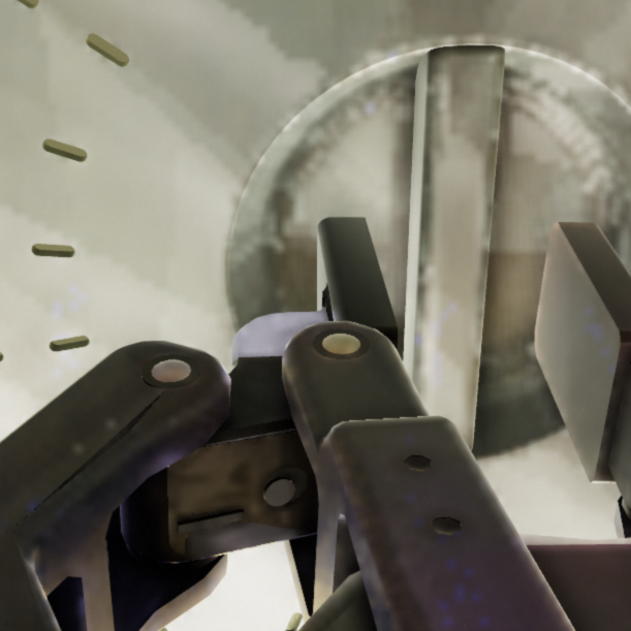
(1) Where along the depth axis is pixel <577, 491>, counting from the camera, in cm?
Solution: The camera sees pixel <577, 491> at a depth of 19.2 cm.
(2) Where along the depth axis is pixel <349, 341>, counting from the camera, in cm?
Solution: The camera sees pixel <349, 341> at a depth of 12.6 cm.
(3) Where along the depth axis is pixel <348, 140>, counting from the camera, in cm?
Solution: The camera sees pixel <348, 140> at a depth of 17.8 cm.
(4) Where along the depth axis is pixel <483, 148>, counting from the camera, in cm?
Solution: The camera sees pixel <483, 148> at a depth of 16.4 cm.
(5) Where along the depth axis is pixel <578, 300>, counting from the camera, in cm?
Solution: The camera sees pixel <578, 300> at a depth of 15.6 cm.
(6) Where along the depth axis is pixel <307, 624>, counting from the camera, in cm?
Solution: The camera sees pixel <307, 624> at a depth of 9.5 cm.
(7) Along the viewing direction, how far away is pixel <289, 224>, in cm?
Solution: The distance between the lens and pixel <289, 224> is 18.3 cm.
